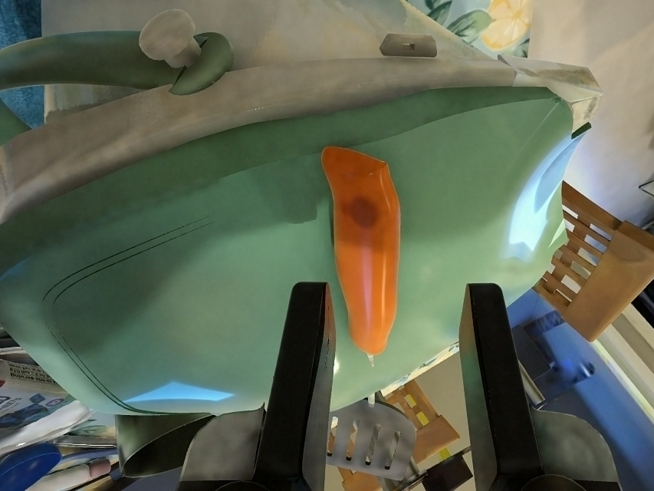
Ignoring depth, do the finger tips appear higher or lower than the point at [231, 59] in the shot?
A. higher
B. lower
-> B
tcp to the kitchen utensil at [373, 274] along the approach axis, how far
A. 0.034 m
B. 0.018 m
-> B
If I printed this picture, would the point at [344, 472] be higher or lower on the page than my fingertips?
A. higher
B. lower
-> B
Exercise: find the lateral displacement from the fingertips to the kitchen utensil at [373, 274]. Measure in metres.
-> Left by 0.006 m
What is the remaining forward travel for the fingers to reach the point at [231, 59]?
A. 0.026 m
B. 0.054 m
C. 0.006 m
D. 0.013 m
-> B
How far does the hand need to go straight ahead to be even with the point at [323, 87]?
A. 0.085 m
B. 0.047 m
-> B
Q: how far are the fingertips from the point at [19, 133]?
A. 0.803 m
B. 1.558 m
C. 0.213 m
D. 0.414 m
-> C
